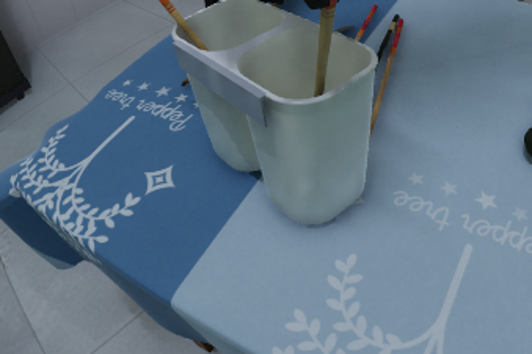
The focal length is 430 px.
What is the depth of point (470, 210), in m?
0.309
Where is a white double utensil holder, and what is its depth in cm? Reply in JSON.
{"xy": [267, 116], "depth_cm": 24.4}
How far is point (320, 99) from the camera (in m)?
0.220
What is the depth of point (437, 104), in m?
0.395
